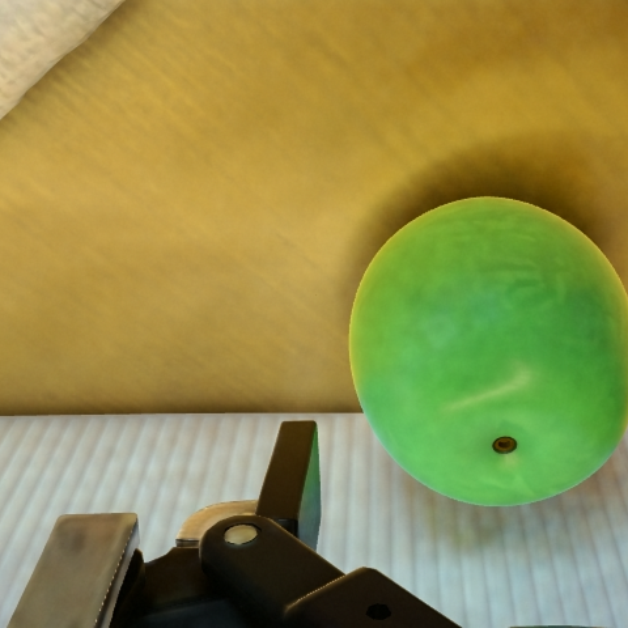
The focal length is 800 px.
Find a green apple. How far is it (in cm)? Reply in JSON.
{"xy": [482, 287], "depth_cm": 18.5}
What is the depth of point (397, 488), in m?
0.25
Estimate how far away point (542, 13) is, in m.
0.20
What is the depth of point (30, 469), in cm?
25.6
